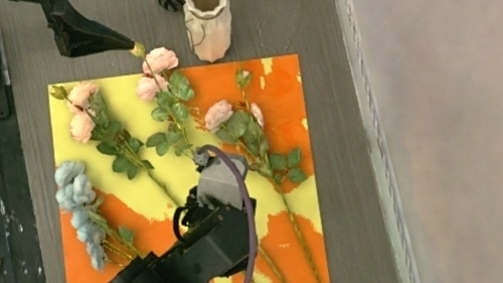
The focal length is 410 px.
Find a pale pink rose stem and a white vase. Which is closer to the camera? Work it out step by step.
Pale pink rose stem: at (245, 130), depth ≈ 84.2 cm
White vase: at (200, 24), depth ≈ 67.7 cm
Comparison: 67.7 < 84.2
Answer: white vase
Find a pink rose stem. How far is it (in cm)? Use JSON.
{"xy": [153, 68], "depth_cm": 81.8}
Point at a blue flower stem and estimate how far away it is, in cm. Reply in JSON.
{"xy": [85, 218], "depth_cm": 79.8}
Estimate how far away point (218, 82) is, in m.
0.865
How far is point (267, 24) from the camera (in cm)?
87.6
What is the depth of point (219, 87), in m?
0.864
